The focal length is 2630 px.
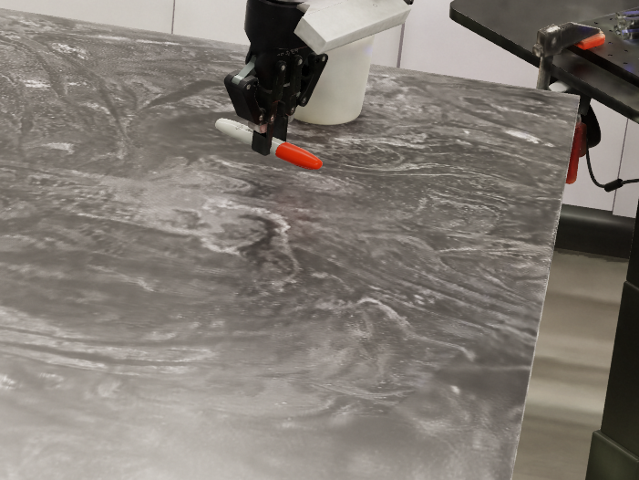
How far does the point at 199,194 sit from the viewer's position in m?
2.645

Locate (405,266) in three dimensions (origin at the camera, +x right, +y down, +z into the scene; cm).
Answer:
(8.3, 2.5, 255.4)

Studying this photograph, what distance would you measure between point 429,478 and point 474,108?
745 mm

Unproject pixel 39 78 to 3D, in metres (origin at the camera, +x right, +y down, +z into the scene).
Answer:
(-0.304, -0.175, 2.848)

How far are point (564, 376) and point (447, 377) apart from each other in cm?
194.9

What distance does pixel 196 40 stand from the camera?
2975 mm

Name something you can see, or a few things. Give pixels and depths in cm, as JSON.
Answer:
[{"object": "red capped marker pen", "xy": [223, 125], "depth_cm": 271.6}]

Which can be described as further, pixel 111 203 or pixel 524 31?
pixel 524 31

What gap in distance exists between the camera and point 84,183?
2642 millimetres

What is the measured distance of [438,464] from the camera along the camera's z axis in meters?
2.252

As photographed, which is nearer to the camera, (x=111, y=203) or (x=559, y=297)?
(x=111, y=203)

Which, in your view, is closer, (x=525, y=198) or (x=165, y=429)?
(x=165, y=429)

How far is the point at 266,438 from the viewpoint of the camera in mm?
2263

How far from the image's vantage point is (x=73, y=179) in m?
2.649

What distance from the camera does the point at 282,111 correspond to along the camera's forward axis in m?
2.680

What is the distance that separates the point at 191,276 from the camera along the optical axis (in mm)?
2497

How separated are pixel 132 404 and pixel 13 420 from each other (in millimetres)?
107

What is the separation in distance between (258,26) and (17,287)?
371 mm
